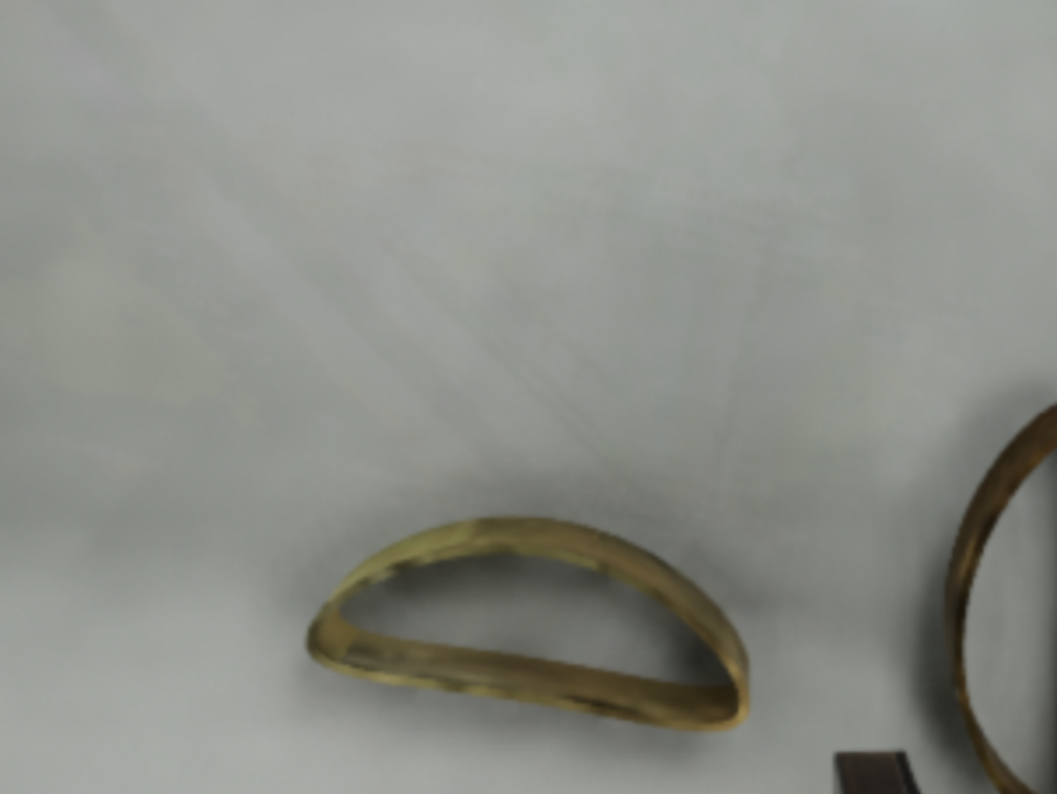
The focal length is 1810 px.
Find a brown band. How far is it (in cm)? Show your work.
Location: (369, 648)
Edge pixels: (343, 580), (744, 645)
Size in pixels = sqrt((744 - 343)^2 + (645 - 580)^2) = 406 px
Real size: about 4.8 cm
Distance = focal length * real size / size in pixels = 1810 * 4.8 / 406 = 21.4 cm
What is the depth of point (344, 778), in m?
0.226
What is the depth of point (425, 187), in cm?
20.9
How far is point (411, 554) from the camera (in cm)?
20.9
